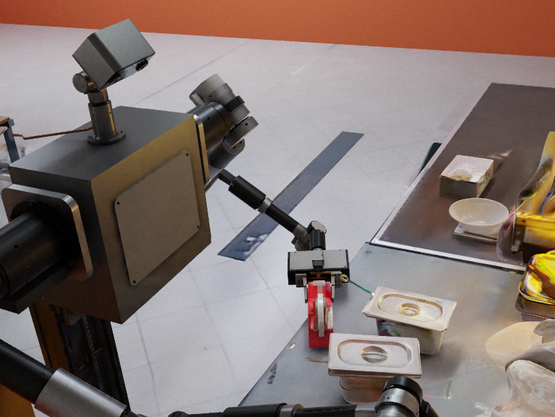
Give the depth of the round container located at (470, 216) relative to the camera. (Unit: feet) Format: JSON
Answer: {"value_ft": 6.7}
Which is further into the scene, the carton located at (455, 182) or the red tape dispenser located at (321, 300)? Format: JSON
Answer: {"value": "carton"}
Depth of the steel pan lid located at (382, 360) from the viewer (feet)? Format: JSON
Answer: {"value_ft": 4.6}
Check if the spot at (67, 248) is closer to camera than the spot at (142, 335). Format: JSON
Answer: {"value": true}
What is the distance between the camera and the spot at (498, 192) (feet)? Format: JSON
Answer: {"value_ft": 7.2}
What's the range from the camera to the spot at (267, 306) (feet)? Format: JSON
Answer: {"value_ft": 10.3}
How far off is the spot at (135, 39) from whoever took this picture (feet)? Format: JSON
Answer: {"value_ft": 3.8}
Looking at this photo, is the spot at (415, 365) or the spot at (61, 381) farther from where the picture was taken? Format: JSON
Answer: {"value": "spot at (415, 365)"}
